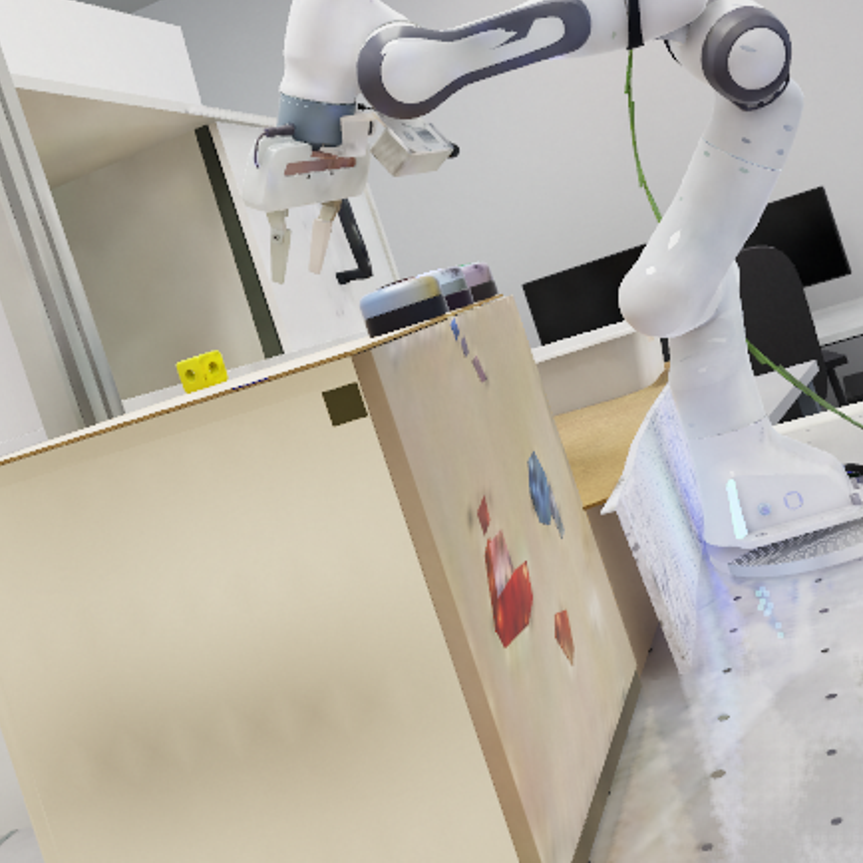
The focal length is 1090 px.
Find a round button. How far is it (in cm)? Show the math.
Pixel: (420, 293)
Edge pixels: (364, 318), (442, 291)
Size in pixels = √((442 - 364)² + (318 - 291)²) = 83 px
True size ≈ 6.8 cm
Depth = focal length · true size / size in pixels = 1090 · 6.8 / 83 = 89.3 cm
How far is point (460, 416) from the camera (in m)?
0.863
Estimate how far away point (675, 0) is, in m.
1.235
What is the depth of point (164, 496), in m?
0.797
